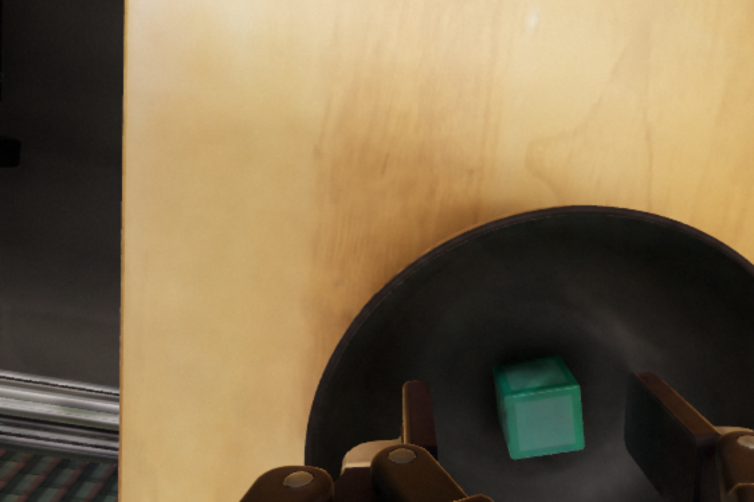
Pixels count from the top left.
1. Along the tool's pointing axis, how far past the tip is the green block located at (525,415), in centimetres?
Close to 5.9 centimetres.
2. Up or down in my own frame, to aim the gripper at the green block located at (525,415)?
Go down.
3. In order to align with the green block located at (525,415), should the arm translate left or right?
I'm going with right.
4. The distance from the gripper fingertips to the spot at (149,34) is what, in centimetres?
That's about 18.5 centimetres.
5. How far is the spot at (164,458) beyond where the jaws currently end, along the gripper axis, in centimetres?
Approx. 9.8 centimetres.
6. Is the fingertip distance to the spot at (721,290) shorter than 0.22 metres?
Yes
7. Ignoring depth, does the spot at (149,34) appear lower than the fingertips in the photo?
No.
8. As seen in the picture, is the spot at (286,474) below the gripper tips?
Yes.
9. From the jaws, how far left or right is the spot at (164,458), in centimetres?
Should be 13.4 centimetres left.
